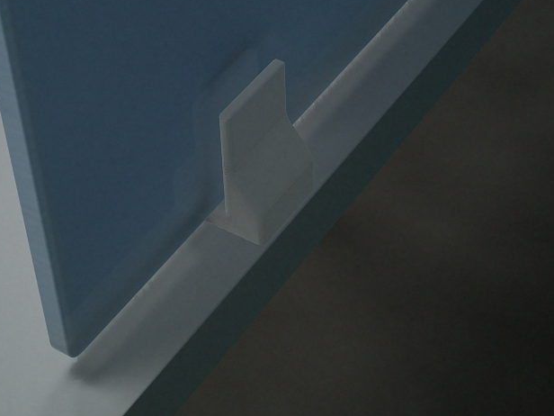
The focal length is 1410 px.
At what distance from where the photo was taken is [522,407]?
131.4 cm

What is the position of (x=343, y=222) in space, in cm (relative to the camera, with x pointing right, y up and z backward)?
(7.0, -1.6, -148.9)

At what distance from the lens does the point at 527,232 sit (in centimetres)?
147.3

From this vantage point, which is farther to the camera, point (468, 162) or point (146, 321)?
point (468, 162)

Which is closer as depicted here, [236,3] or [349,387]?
[236,3]

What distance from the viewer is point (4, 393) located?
396mm

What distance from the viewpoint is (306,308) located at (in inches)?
55.36

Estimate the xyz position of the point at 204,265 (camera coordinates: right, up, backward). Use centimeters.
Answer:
(-2.2, -1.7, -42.9)

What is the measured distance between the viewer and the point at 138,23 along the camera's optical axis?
356 mm

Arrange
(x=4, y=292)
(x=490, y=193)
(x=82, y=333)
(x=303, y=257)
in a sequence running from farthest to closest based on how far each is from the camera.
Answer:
(x=490, y=193)
(x=303, y=257)
(x=4, y=292)
(x=82, y=333)

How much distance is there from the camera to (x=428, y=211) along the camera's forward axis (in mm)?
1499

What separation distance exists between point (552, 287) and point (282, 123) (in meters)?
1.03

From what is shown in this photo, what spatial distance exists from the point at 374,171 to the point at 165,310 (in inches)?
4.22

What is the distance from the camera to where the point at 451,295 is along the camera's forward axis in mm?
1414

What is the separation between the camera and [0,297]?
42.2 centimetres

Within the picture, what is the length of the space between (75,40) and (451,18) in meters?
0.21

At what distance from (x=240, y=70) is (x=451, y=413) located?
0.94 meters

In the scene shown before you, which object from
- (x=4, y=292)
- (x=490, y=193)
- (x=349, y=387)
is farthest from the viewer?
(x=490, y=193)

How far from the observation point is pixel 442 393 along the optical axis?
1328 mm

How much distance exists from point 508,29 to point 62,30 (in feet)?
4.72

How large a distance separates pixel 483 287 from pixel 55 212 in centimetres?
110.0

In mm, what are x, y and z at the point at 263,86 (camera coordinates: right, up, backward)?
(-4, 36, -414)

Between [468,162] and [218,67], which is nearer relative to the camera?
[218,67]
